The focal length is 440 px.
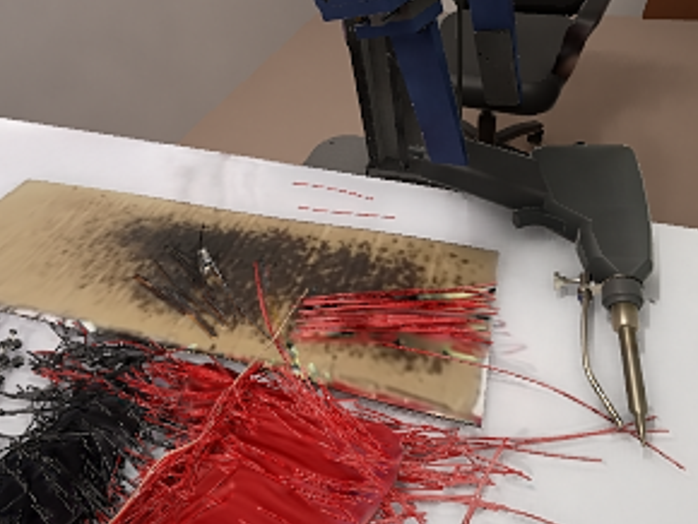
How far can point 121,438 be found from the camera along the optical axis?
23.6cm

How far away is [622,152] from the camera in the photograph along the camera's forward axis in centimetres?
26.8

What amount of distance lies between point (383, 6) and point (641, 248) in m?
0.181

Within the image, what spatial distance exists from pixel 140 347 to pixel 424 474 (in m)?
0.175

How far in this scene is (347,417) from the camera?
0.219 meters

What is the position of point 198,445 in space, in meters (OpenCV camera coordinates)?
(-0.066, 0.083, 0.214)

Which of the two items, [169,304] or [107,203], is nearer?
[169,304]

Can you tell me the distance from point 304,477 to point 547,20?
4.210 feet

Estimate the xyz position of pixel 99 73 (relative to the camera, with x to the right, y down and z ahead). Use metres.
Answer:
(-0.807, -0.636, 1.515)

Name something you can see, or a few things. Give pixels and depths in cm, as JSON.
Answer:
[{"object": "dark grey soldering gun", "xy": [619, 246], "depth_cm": 22.6}, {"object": "tan rectangular board", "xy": [42, 243], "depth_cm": 35.1}]

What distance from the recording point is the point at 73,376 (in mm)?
270

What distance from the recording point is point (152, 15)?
163.4 cm

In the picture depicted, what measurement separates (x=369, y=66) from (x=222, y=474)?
2.201ft

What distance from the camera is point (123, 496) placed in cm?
22.3

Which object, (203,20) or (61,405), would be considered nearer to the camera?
(61,405)

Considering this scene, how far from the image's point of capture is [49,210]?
0.375 metres

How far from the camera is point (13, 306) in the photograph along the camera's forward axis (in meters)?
0.315

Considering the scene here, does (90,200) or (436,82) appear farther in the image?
(90,200)
